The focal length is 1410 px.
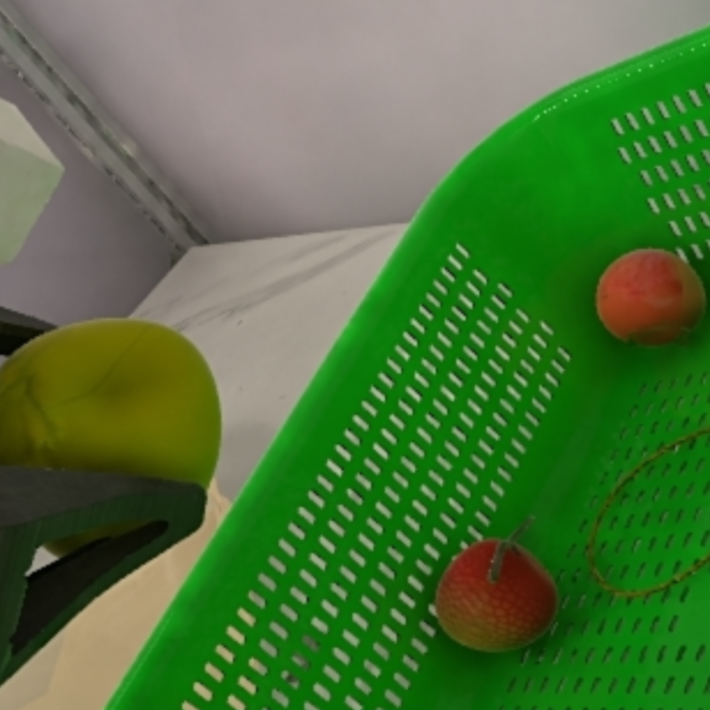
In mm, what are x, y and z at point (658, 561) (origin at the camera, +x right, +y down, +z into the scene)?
(101, 69, 478)

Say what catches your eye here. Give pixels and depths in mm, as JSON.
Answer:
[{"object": "small red fake fruit", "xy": [496, 609], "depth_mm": 468}]

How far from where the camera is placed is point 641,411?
547mm

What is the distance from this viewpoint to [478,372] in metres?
0.542

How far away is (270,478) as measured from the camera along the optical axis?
479 mm

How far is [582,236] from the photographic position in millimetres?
577

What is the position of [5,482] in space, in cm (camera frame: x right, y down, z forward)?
(-7.8, 2.8, 31.3)

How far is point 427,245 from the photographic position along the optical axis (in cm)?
54.8

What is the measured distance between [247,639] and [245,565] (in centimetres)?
2.4

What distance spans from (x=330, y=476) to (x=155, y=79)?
59.1cm

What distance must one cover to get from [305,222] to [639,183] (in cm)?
50.6

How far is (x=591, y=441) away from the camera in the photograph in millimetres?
553

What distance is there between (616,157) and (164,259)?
674mm

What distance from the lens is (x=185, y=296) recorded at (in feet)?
3.440

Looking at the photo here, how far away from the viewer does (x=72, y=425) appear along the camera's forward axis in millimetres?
348

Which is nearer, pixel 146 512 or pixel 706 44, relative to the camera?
pixel 146 512

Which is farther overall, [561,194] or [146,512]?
[561,194]
